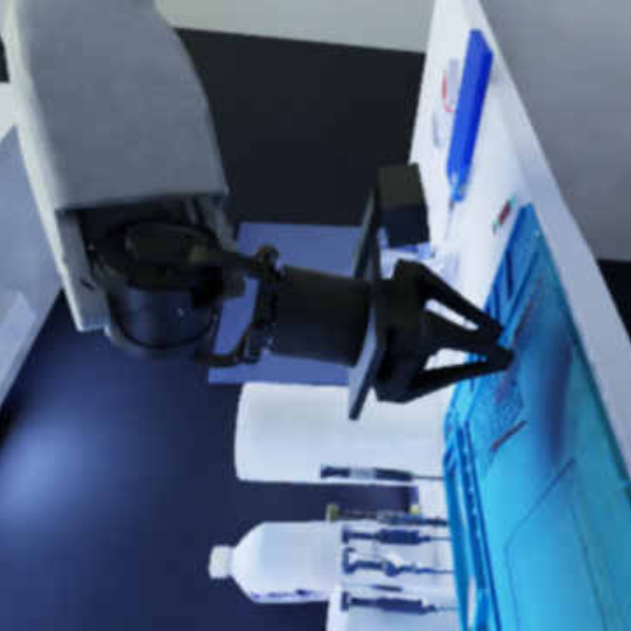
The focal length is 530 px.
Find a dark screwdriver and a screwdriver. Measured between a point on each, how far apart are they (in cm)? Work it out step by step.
Dark screwdriver: pixel (349, 600), depth ≈ 45.8 cm
Screwdriver: pixel (346, 561), depth ≈ 48.4 cm
Gap in the image plane ≈ 2.2 cm
Depth gap = 48.4 - 45.8 = 2.6 cm
Distance = sqrt(gap in the image plane^2 + depth gap^2) = sqrt(2.2^2 + 2.6^2) = 3.4 cm
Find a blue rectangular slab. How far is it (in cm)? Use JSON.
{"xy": [465, 142], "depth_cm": 51.9}
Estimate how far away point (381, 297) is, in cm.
31.1
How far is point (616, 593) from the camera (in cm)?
23.7
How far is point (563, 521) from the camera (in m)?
0.293
